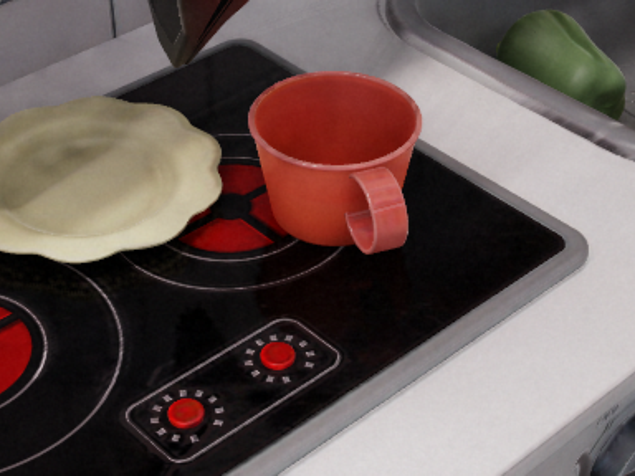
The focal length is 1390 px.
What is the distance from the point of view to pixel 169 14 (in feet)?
1.460

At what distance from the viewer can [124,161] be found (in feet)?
1.684

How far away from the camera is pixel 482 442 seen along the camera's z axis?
413mm

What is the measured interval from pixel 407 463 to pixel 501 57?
0.278 m

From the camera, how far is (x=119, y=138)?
52.2 cm

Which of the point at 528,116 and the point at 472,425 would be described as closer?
the point at 472,425

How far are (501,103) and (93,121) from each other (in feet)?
0.530

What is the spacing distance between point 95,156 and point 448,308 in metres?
0.150

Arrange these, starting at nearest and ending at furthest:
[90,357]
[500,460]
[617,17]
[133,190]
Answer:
[500,460]
[90,357]
[133,190]
[617,17]

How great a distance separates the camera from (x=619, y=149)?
20.73 inches

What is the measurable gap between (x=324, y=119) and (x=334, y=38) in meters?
0.103

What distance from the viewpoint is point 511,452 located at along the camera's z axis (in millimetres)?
410

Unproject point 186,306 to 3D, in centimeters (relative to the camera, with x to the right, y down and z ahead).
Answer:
(-4.3, 2.2, 45.4)

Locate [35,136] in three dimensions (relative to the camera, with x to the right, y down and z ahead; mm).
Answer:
(-104, -38, 516)

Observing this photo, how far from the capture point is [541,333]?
1.478 ft

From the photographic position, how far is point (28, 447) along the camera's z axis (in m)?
0.406

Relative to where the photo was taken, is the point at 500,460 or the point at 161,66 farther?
the point at 161,66
